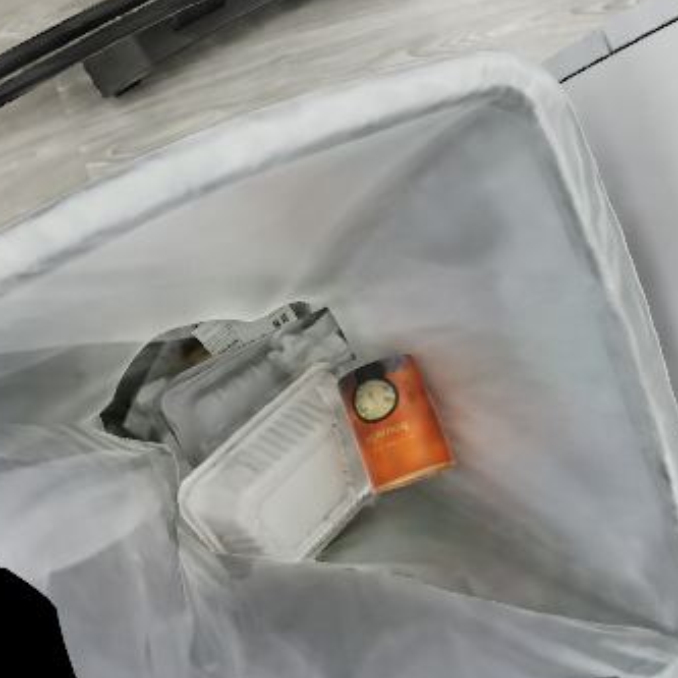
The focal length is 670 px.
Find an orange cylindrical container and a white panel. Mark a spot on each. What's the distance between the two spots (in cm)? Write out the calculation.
Orange cylindrical container: at (383, 416), depth ≈ 56.3 cm
White panel: at (593, 41), depth ≈ 38.3 cm
Gap in the image plane ≈ 28.5 cm
Depth gap = 56.3 − 38.3 = 18.0 cm
Distance = √(gap in the image plane² + depth gap²) = √(28.5² + 18.0²) = 33.7 cm
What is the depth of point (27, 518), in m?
0.32
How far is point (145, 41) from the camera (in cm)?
78.8
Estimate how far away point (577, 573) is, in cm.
46.8
